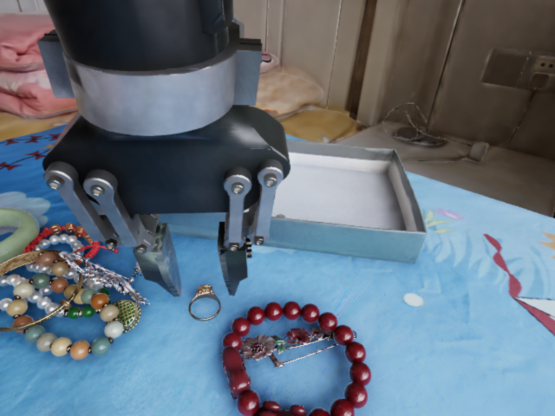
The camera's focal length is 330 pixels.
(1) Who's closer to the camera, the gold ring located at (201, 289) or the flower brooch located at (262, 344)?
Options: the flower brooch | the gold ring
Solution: the flower brooch
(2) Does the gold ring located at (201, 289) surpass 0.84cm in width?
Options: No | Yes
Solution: Yes
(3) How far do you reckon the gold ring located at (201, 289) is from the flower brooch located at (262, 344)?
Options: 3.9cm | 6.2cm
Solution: 6.2cm
